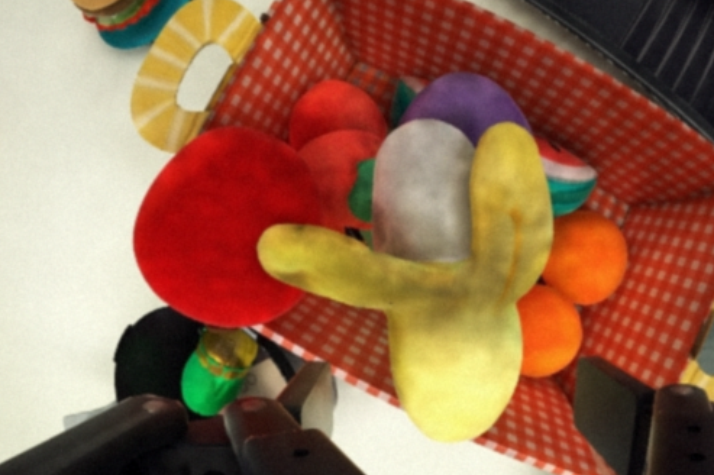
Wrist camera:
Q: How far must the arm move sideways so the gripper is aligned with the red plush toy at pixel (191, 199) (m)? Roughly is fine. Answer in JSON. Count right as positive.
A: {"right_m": -0.09}
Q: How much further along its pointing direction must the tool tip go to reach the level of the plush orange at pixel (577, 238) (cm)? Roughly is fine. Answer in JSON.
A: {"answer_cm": 11}
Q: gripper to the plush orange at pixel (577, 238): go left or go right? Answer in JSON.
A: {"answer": "right"}
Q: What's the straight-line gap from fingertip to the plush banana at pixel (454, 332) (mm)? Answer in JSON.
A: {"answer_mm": 17}
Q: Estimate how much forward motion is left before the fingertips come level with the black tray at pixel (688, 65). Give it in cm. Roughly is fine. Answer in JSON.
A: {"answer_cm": 16}
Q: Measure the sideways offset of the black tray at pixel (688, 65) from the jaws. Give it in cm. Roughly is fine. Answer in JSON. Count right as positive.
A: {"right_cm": 20}
